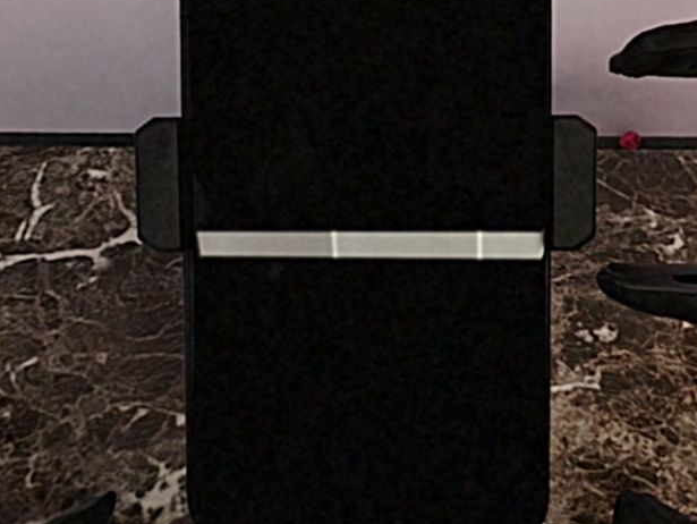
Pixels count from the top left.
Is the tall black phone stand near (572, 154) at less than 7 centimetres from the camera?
nope
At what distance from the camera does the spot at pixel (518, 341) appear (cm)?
10.5 centimetres
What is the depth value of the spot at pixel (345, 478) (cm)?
11.1 centimetres
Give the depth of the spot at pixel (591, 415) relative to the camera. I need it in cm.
30.8 centimetres
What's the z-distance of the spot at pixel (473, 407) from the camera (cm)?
10.7 centimetres
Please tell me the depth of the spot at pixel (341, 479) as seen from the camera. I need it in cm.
11.1 centimetres
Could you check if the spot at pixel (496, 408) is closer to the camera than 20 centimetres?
yep
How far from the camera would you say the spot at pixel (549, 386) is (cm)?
10.6 centimetres
